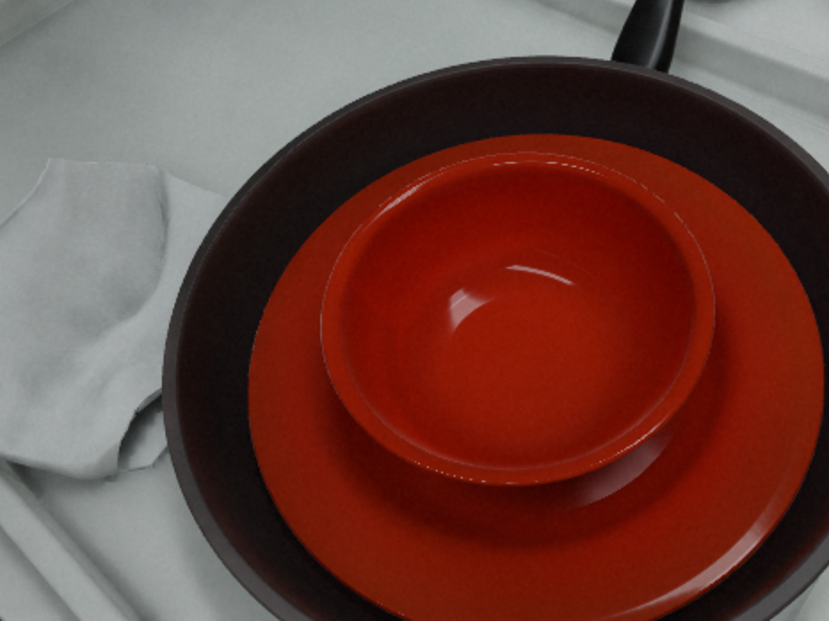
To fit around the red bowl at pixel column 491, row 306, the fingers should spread 162 millimeters.
